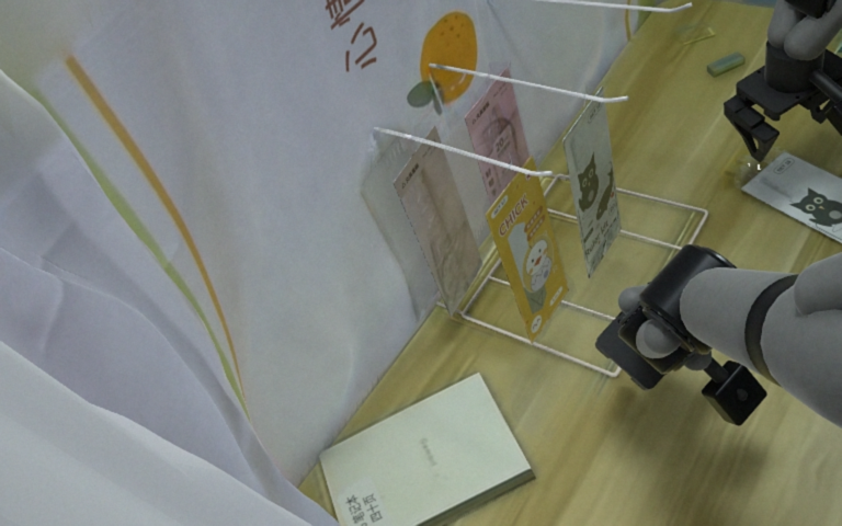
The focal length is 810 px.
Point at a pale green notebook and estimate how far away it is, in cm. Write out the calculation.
Pixel: (400, 471)
Edge pixels: (335, 511), (507, 425)
Size in pixels = √((507 − 335)² + (511 − 425)²) = 192 px
True size ≈ 20.5 cm
Depth = focal length × true size ÷ size in pixels = 810 × 20.5 ÷ 192 = 86.5 cm
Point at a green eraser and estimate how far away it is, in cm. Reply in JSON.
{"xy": [731, 61], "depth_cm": 112.4}
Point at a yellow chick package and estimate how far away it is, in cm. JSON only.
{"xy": [535, 252], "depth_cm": 80.6}
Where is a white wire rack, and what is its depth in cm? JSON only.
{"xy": [497, 264], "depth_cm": 102.1}
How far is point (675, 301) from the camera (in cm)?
56.8
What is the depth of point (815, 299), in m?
0.370
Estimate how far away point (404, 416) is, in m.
0.917
